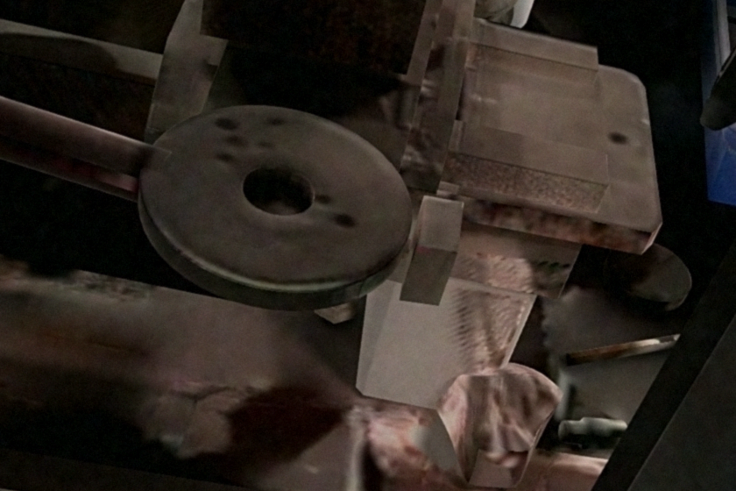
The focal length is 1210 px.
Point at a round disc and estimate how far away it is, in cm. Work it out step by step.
Pixel: (643, 273)
Edges: (607, 256), (686, 295)
Span in the image = sqrt((686 - 607)^2 + (295 - 256)^2) = 88 px
Actual span ≈ 5.5 cm
Depth = focal length * actual span / span in the image = 1210 * 5.5 / 88 = 75.6 cm
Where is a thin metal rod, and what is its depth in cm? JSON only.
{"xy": [648, 343], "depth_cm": 73.6}
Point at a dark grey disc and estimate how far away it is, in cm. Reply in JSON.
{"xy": [219, 191], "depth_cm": 43.6}
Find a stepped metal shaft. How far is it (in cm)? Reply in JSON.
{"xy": [599, 439], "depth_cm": 66.7}
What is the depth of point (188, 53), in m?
0.528
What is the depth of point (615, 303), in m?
0.766
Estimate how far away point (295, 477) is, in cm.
63.3
